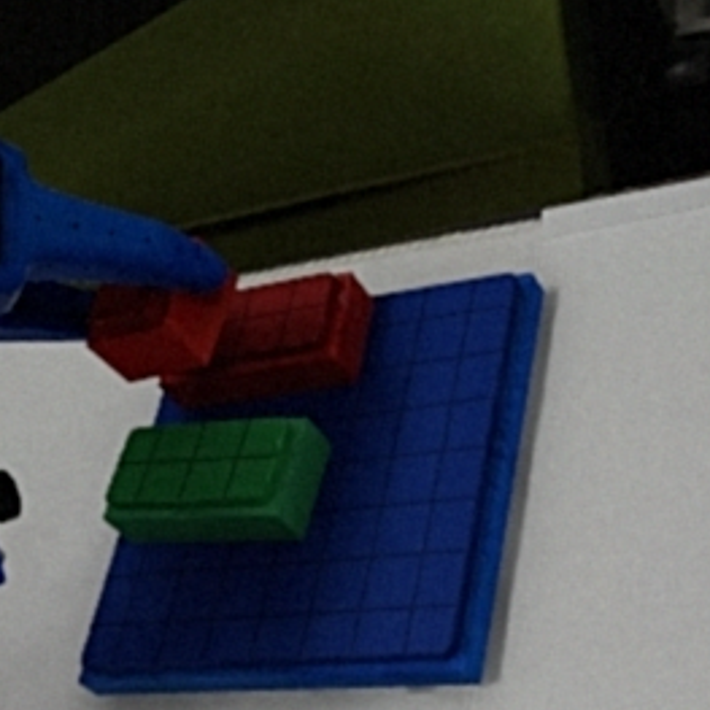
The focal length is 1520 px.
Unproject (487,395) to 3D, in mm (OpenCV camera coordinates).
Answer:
(37, 11, 424)

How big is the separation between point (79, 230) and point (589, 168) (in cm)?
55.1

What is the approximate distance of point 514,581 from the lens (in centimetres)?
40.1

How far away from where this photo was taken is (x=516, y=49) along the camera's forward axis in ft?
3.187

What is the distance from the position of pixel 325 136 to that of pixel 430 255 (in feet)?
1.771

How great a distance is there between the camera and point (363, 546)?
41.4 centimetres

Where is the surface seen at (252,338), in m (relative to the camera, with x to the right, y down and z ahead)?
(-0.031, -0.005, 0.456)

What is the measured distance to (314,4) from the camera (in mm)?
1117

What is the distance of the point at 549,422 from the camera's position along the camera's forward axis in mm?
426

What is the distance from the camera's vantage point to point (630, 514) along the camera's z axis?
0.395 metres

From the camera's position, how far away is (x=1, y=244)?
1.258 feet

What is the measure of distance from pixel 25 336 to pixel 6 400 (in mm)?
126

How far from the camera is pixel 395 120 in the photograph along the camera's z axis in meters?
0.990

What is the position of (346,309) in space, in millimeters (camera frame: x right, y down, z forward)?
(-2, -14, 454)

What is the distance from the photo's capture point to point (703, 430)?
399 mm

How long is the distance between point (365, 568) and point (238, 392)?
8.4 cm
